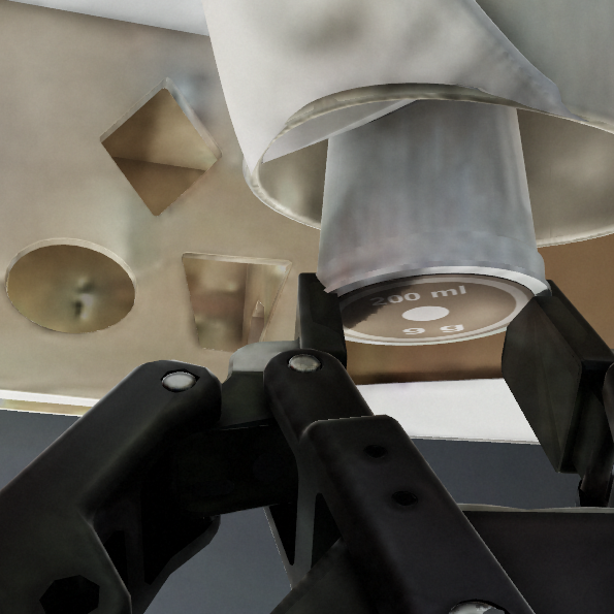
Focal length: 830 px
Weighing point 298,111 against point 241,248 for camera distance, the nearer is point 298,111.
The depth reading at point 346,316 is 165 mm.
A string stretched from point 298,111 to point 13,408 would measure 310 mm.
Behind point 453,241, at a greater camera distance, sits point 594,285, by 141 mm.
